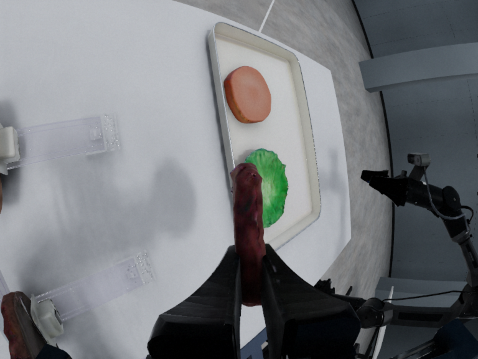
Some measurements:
Query: Work out how the tool tip must move in its own frame to touch the clear shelf pusher rack at (76, 134). Give it in cm. Just the number. Positive means right and down and forward.
Result: -15.6, -6.5, 8.0
Query: Work out how the tool tip must move in its own frame to touch the pinkish-brown disc at (256, 93). Give it in cm. Just the number. Positive means right and down and forward.
Result: 2.5, -11.1, 26.6
